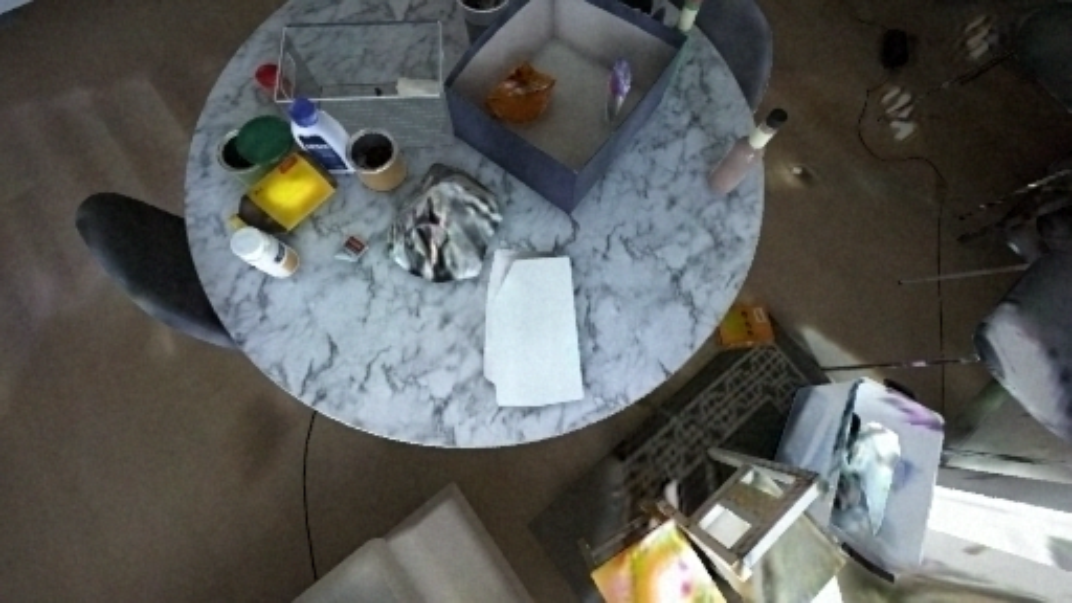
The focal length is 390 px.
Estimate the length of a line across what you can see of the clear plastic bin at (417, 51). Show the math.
Real size: about 16.7 cm
Opposite edges: (361, 21), (364, 127)
Size in the image = sqrt((364 - 361)^2 + (127 - 21)^2) = 106 px
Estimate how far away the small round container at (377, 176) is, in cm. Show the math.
Real size: about 8.0 cm
Opposite edges: (358, 174), (397, 144)
Size in the image = sqrt((397 - 358)^2 + (174 - 144)^2) = 49 px
Distance from the camera = focal length * real size / size in the image = 390 * 8.0 / 49 = 63.7 cm
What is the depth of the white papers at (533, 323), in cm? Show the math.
Real size: about 25.4 cm
Opposite edges: (533, 251), (533, 405)
Size in the image = 405 - 251 = 154 px
Distance from the camera = focal length * real size / size in the image = 390 * 25.4 / 154 = 64.3 cm
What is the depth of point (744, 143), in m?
0.607
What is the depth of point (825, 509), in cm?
105.9
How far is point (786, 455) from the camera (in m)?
1.266
